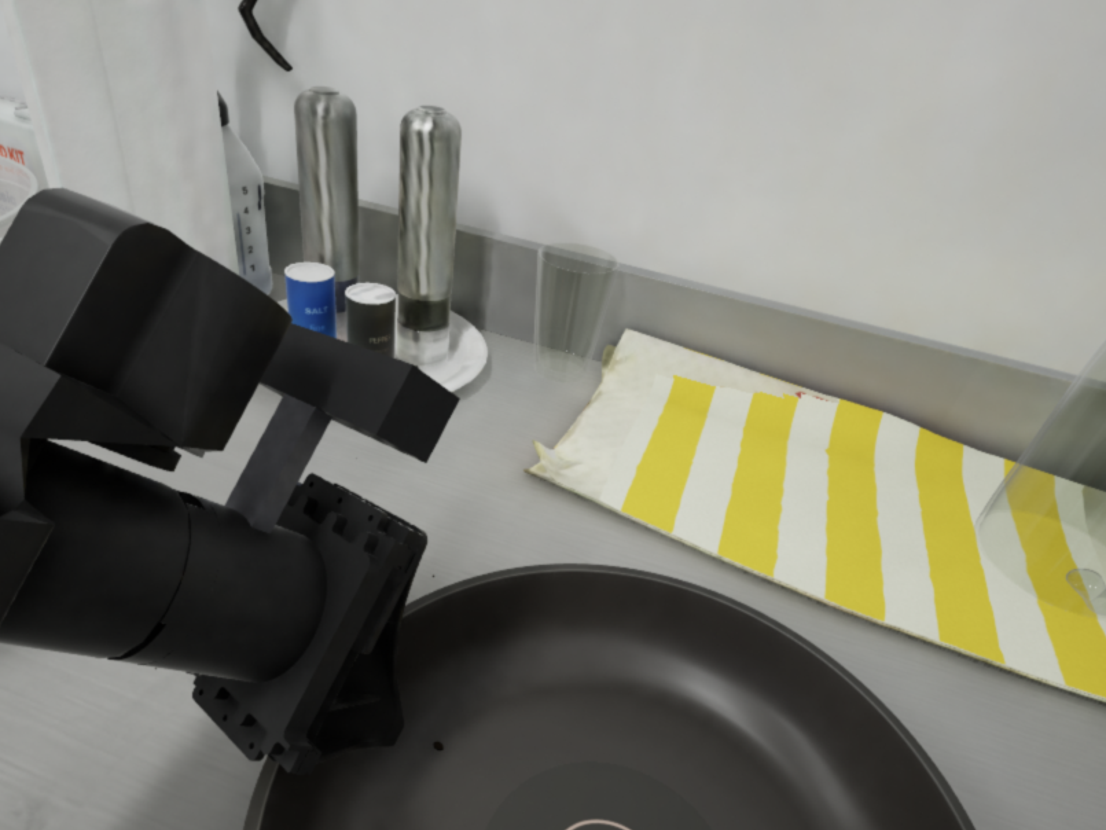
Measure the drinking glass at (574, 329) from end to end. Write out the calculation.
Actual span ≈ 12.9 cm
Endpoints: (572, 381), (579, 243)
Apparent span = √((579 − 572)² + (381 − 243)²) = 138 px
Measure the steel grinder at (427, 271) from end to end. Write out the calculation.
Actual span ≈ 22.0 cm
Endpoints: (425, 366), (431, 106)
Apparent span = √((431 − 425)² + (366 − 106)²) = 260 px
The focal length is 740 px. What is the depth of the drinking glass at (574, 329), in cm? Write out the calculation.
Depth = focal length × actual span / apparent span = 740 × 12.9 / 138 = 69.2 cm
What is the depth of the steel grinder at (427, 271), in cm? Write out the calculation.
Depth = focal length × actual span / apparent span = 740 × 22.0 / 260 = 62.6 cm
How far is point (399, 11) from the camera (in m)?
0.66
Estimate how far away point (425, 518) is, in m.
0.54
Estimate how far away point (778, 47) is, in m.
0.59
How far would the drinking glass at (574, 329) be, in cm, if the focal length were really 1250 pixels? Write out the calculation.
Depth = focal length × actual span / apparent span = 1250 × 12.9 / 138 = 116.8 cm
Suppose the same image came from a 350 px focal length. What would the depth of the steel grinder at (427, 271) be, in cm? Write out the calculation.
Depth = focal length × actual span / apparent span = 350 × 22.0 / 260 = 29.6 cm
